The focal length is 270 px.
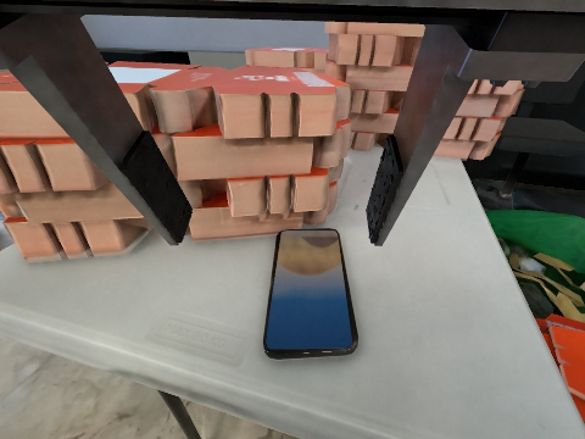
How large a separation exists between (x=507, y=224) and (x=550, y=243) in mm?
158

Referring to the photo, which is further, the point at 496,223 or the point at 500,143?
the point at 500,143

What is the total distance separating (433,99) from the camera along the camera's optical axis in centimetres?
7.1

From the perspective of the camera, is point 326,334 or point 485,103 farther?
point 485,103

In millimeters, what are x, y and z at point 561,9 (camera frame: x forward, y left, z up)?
(44, -49, 38)

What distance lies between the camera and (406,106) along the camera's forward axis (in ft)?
0.299

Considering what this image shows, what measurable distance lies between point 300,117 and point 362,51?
366 millimetres

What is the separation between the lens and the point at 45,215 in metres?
0.315

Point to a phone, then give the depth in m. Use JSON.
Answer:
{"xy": [326, 303], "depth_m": 0.261}

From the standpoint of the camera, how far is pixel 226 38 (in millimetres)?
1563

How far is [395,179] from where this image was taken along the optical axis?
3.81 inches

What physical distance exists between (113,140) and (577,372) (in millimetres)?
630

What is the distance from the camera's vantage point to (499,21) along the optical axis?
5.0 centimetres

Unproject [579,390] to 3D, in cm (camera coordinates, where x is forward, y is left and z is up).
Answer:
(35.4, -42.2, -25.1)

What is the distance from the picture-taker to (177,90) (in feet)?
0.898

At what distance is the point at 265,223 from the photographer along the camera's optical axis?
353mm

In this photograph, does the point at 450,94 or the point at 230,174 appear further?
the point at 230,174

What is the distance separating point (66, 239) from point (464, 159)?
27.30 inches
